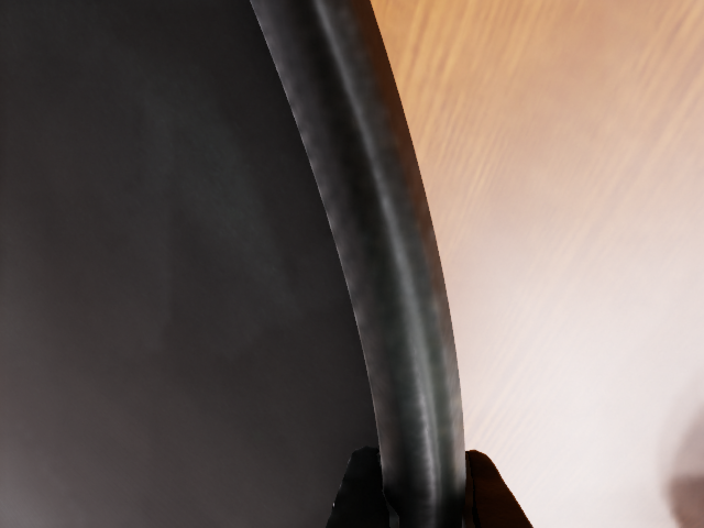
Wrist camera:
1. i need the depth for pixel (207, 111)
Depth: 11 centimeters.
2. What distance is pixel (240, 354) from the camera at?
Approximately 13 centimeters.
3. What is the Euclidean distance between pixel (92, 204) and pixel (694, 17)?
Looks like 11 centimeters.
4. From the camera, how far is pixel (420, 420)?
It's about 8 centimeters away.
